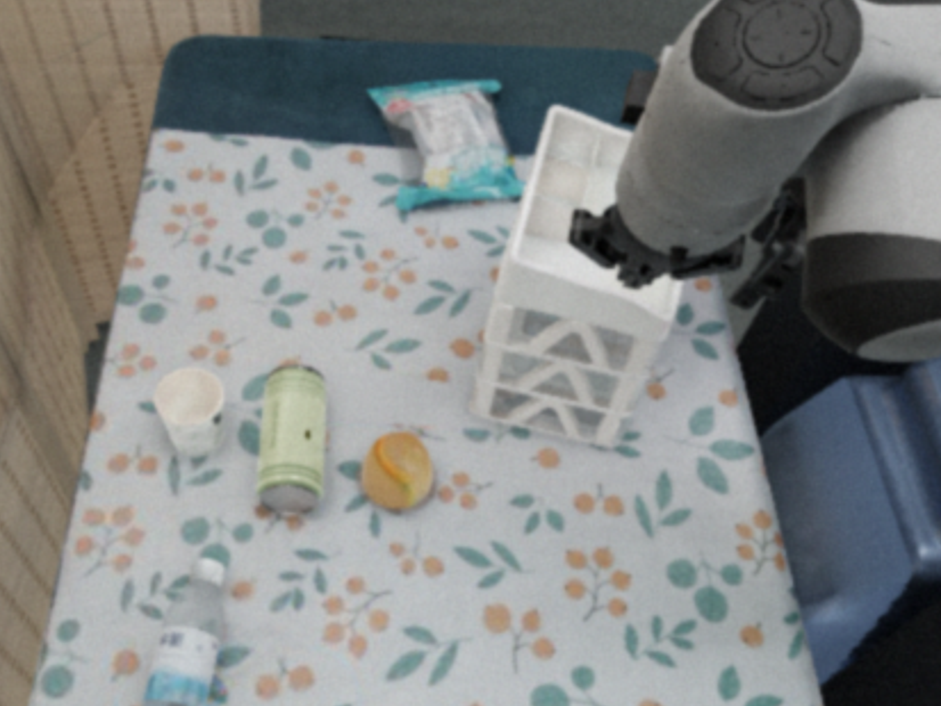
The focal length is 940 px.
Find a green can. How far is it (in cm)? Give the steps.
Location: (297, 390)
Edge pixels: (288, 514), (294, 364)
Size in pixels = √((294 − 288)² + (514 − 364)²) = 150 px
True size ≈ 15.5 cm
Depth = focal length × true size / size in pixels = 940 × 15.5 / 150 = 97.1 cm
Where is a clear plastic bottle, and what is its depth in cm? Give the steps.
Location: (172, 682)
Edge pixels: (155, 657), (214, 671)
Size in pixels = √((214 − 155)² + (671 − 657)²) = 61 px
True size ≈ 5.4 cm
Depth = focal length × true size / size in pixels = 940 × 5.4 / 61 = 83.2 cm
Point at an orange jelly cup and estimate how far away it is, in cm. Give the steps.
Location: (386, 481)
Edge pixels: (369, 447), (426, 504)
Size in pixels = √((426 − 369)² + (504 − 447)²) = 81 px
True size ≈ 8.5 cm
Depth = focal length × true size / size in pixels = 940 × 8.5 / 81 = 98.6 cm
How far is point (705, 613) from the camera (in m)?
0.90
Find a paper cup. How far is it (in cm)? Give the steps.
Location: (199, 431)
Edge pixels: (189, 369), (189, 455)
Size in pixels = 455 − 369 = 86 px
True size ≈ 8.9 cm
Depth = focal length × true size / size in pixels = 940 × 8.9 / 86 = 97.3 cm
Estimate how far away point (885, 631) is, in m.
1.12
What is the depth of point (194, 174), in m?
1.22
